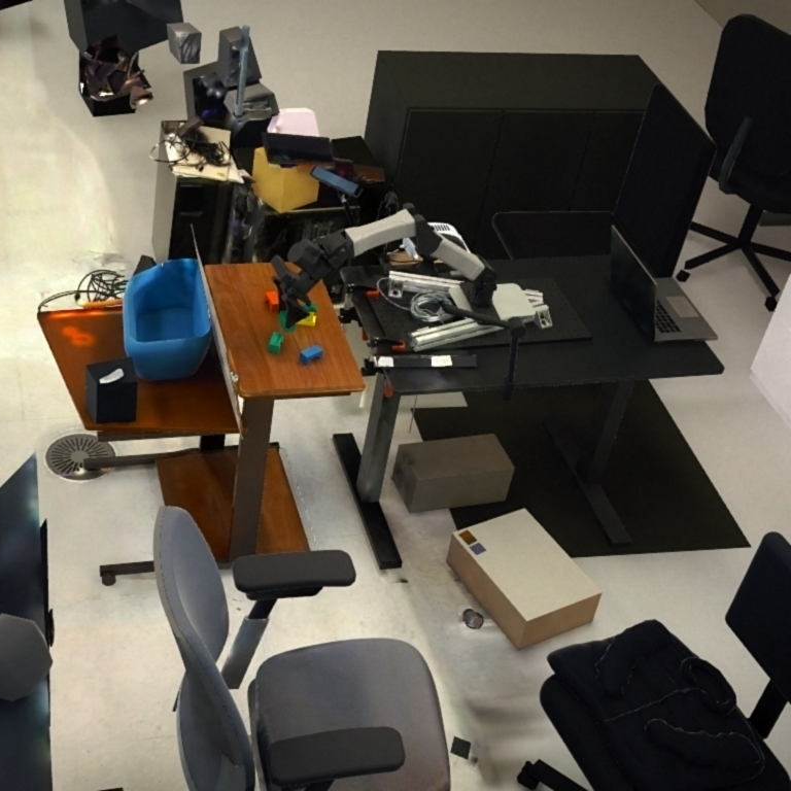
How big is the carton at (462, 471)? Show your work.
Actual size: about 39.5 cm
Edges: (392, 480), (513, 466)
Apparent size = sqrt((513 - 392)^2 + (480 - 466)^2) = 122 px
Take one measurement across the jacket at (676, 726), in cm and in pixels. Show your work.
Actual size: about 41.2 cm
Edges: (613, 636), (718, 787)
Apparent size = sqrt((718 - 613)^2 + (787 - 636)^2) = 184 px
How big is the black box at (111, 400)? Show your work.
Actual size: about 16.8 cm
Edges: (111, 360), (111, 423)
Apparent size = 423 - 360 = 63 px
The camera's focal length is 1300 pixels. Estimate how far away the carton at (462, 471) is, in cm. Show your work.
Distance = focal length * actual size / apparent size = 1300 * 39.5 / 122 = 420.9 cm
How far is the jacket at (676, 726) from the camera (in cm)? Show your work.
Distance = focal length * actual size / apparent size = 1300 * 41.2 / 184 = 291.1 cm
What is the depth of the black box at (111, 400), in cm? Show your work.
Distance = focal length * actual size / apparent size = 1300 * 16.8 / 63 = 346.7 cm
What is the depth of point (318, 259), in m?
3.42
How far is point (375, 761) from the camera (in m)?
2.47
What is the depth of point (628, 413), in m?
4.70
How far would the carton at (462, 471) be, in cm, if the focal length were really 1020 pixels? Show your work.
Distance = focal length * actual size / apparent size = 1020 * 39.5 / 122 = 330.2 cm
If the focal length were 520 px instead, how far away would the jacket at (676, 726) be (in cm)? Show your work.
Distance = focal length * actual size / apparent size = 520 * 41.2 / 184 = 116.4 cm
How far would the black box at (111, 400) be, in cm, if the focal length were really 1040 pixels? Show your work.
Distance = focal length * actual size / apparent size = 1040 * 16.8 / 63 = 277.3 cm
